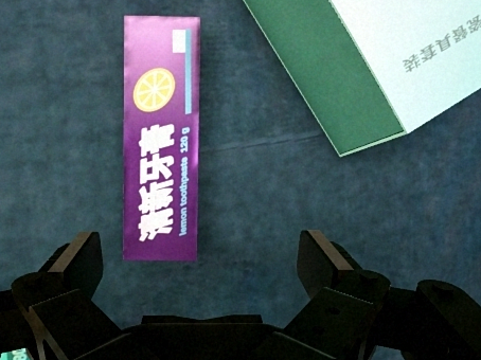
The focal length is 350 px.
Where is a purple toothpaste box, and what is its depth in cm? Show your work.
Pixel: (147, 136)
Edges: (160, 260), (162, 15)
Span in pixels = √((162 − 160)² + (260 − 15)²) = 245 px
Actual span ≈ 18.3 cm
Depth = focal length × actual span ÷ span in pixels = 350 × 18.3 ÷ 245 = 26.1 cm
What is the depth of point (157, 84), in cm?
25.9
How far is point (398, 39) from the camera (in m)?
0.20
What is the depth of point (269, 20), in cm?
27.6
